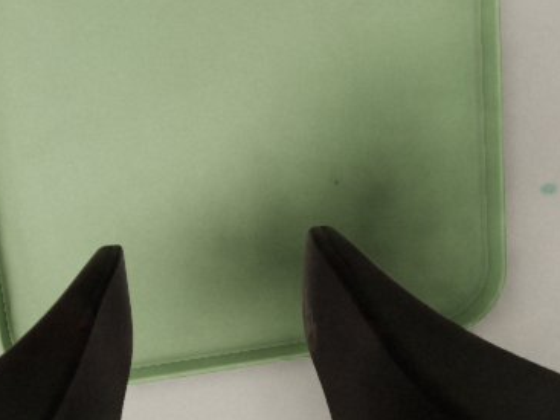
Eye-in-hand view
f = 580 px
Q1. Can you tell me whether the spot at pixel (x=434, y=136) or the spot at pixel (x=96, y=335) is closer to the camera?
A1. the spot at pixel (x=96, y=335)

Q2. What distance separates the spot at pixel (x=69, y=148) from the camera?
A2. around 263 millimeters

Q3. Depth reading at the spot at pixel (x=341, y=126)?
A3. around 302 millimeters

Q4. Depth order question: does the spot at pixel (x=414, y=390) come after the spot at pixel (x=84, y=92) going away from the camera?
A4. no

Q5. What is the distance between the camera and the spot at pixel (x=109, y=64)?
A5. around 264 millimeters

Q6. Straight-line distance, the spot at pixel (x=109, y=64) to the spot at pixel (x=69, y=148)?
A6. around 44 millimeters

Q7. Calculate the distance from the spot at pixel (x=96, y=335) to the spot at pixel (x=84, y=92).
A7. around 200 millimeters

